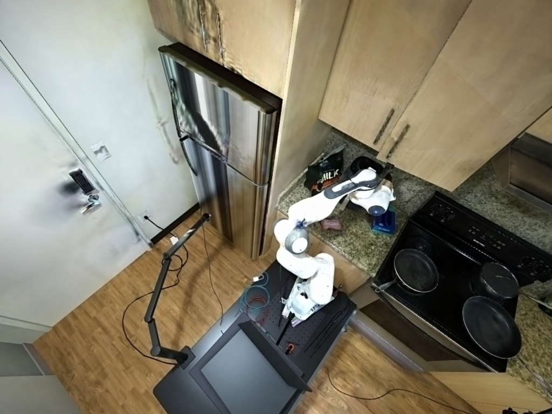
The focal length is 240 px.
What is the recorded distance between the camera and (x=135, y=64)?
1.367m

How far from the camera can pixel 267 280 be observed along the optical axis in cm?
156.8

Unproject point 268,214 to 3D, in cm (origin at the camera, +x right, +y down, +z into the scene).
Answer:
(-5.4, 5.4, 180.3)

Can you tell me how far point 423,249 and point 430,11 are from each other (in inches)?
52.01

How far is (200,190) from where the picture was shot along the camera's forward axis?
6.931 ft

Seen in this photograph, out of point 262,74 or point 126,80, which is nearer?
point 262,74

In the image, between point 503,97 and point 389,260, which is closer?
point 503,97

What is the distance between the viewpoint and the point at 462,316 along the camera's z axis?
1383mm

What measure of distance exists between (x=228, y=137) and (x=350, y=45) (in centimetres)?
72.4

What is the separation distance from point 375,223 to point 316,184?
19.55 inches

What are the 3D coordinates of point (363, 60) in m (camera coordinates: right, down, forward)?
(0.395, -0.659, 1.098)

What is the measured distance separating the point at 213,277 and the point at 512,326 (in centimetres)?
218.2

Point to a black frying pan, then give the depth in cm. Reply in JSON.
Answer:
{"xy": [427, 278], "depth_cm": 151.5}

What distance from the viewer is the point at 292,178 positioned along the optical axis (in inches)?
68.66

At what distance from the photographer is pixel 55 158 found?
4.320 ft

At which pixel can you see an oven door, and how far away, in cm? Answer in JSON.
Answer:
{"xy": [381, 314], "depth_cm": 169.9}

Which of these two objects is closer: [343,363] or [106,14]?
[106,14]

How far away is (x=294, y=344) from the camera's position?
139.2 centimetres

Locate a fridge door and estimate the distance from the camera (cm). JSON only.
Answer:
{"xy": [240, 220], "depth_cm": 196.5}

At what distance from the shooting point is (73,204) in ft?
5.067
